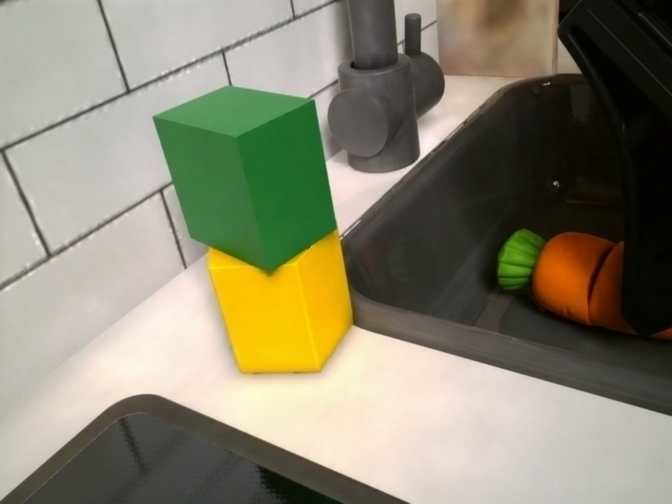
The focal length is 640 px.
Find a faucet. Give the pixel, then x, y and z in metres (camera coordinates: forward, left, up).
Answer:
(383,138), at (0.288, -0.022, 0.051)

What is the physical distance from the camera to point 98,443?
0.581 ft

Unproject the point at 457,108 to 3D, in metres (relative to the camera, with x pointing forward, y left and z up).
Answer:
(0.363, -0.069, 0.082)

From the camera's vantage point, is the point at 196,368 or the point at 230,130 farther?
the point at 196,368

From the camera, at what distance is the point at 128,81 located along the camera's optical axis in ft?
0.717

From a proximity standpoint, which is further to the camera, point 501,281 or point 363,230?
point 501,281

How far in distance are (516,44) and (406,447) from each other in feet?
0.965

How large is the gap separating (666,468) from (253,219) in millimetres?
114

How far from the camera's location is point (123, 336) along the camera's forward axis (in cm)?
22.4

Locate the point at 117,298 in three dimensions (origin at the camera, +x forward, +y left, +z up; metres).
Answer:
(0.231, 0.079, -0.017)

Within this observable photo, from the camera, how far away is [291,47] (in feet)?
0.944

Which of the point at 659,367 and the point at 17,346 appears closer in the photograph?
the point at 17,346

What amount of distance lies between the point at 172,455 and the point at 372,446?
53 millimetres

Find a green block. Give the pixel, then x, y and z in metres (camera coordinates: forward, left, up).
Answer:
(218, 147), at (0.157, 0.029, 0.026)

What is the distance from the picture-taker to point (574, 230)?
0.347 m

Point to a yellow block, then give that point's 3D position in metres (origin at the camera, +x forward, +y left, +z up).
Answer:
[282, 327], at (0.185, 0.016, -0.022)

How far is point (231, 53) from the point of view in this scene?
0.843ft

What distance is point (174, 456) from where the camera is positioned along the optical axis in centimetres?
16.9

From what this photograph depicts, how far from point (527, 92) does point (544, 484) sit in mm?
269

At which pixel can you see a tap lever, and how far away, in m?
(415, 40), 0.315 m

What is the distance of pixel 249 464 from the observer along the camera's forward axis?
16.2 cm
